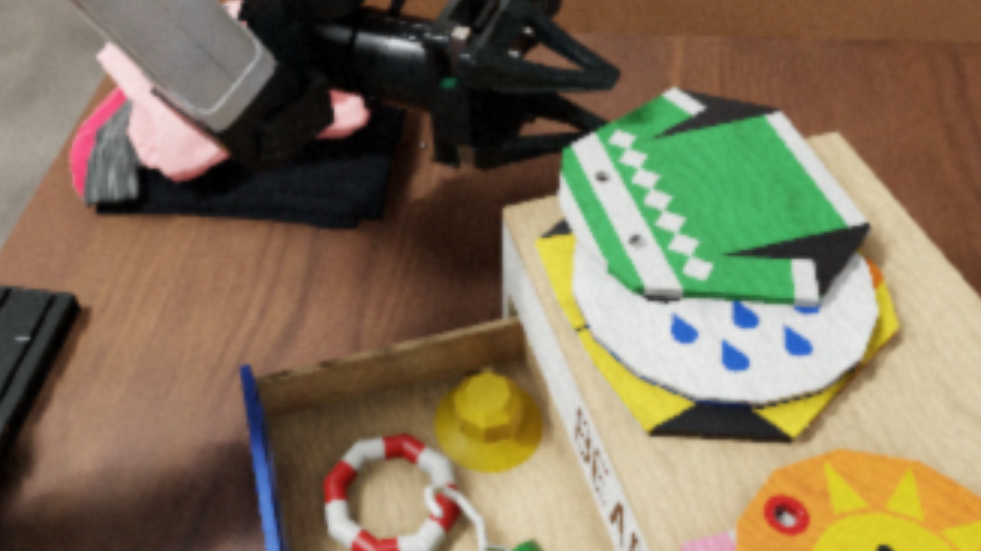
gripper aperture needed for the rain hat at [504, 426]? 2.2 inches, roughly.
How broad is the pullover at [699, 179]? 5.7 inches
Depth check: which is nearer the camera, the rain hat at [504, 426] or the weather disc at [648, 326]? Looks like the weather disc.
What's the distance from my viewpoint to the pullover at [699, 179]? About 21.3 inches.
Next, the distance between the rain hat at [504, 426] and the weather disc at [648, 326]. About 5.2 inches.
